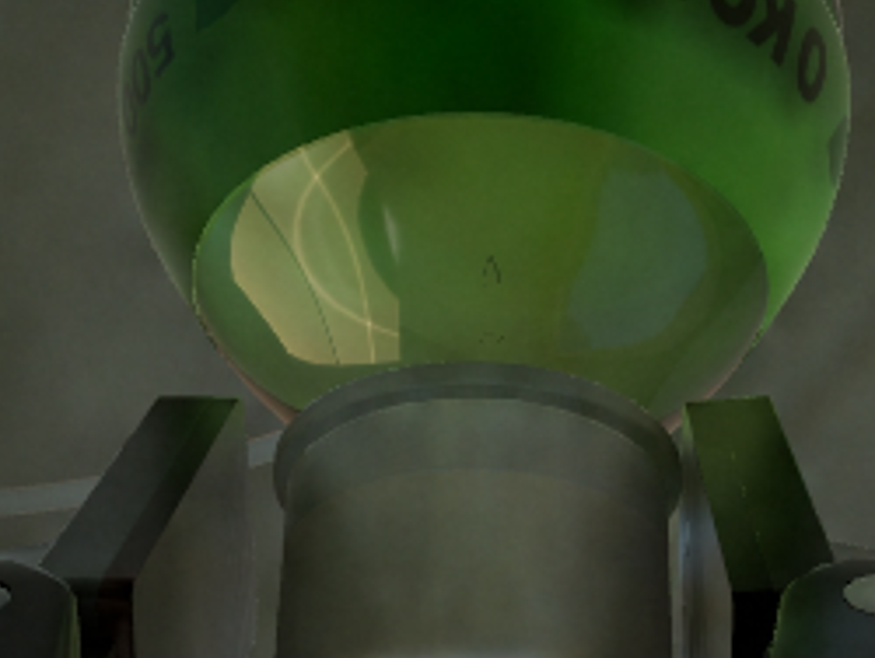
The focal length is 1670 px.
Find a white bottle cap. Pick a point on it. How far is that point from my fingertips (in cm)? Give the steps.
Where the fingertips would meet: at (463, 511), depth ≈ 13.7 cm
White bottle cap: at (390, 621), depth ≈ 11.2 cm
Forward = object depth - fingertip depth = 11.2 - 13.7 = -2.5 cm
Right of the fingertips ≈ -0.4 cm
Down from the fingertips ≈ 0.6 cm
Total distance = √(forward² + right² + down²) = √((-2.5)² + (-0.4)² + 0.6²) = 2.6 cm
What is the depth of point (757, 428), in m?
0.124
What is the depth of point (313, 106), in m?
0.125
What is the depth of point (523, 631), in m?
0.112
